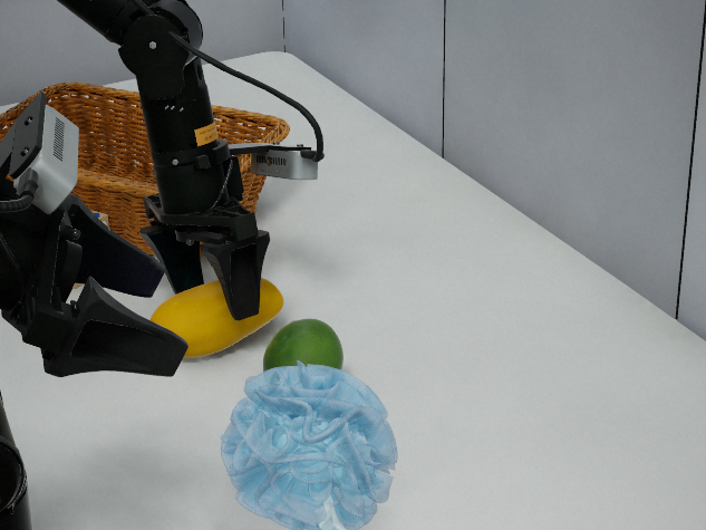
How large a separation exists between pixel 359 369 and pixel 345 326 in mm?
73

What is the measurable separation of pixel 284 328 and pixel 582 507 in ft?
0.926

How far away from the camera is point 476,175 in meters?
1.621

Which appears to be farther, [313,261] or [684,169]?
[313,261]

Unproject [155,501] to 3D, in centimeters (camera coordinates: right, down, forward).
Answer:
(-14.7, 17.6, 114.2)

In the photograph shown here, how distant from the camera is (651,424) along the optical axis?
4.000ft

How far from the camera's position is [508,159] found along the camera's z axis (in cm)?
155.4

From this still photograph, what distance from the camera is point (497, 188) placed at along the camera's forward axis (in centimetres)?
158.7

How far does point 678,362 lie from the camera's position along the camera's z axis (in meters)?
1.300

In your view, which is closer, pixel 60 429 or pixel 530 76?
pixel 60 429

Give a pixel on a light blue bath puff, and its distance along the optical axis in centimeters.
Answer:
(324, 429), 107.9 centimeters

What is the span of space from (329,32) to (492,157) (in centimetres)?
37.2

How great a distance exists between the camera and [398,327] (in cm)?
135.7

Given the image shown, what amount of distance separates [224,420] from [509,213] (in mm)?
446

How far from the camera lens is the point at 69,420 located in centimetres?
123.8

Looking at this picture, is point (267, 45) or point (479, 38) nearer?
point (479, 38)

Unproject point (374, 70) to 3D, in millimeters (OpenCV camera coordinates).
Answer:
(25, -226, 1779)

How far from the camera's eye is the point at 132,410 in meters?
1.249
